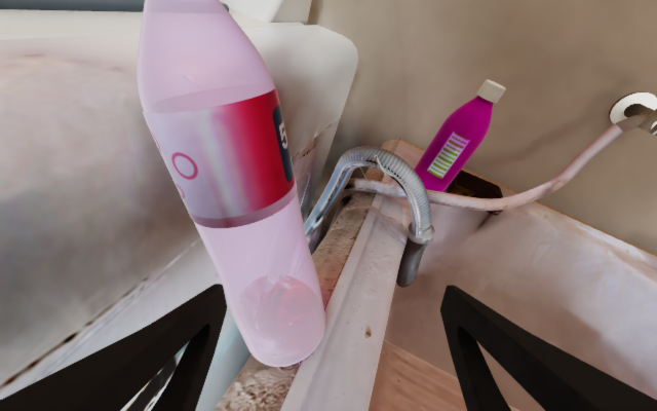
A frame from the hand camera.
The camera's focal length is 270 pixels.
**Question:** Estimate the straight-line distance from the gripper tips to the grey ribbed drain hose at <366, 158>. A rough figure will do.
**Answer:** Estimated at 22 centimetres.

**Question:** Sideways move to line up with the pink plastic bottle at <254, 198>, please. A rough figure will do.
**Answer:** About 4 centimetres left, I think.

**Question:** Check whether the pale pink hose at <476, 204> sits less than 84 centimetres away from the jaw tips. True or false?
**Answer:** true

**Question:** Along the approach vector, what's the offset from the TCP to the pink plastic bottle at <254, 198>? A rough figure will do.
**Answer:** 3 centimetres more.

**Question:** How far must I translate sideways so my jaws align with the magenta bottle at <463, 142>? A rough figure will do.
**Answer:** About 19 centimetres right, I think.

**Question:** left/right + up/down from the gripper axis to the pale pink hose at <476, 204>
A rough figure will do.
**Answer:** Go 20 centimetres right and 9 centimetres down.

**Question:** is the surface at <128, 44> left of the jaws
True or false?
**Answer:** true

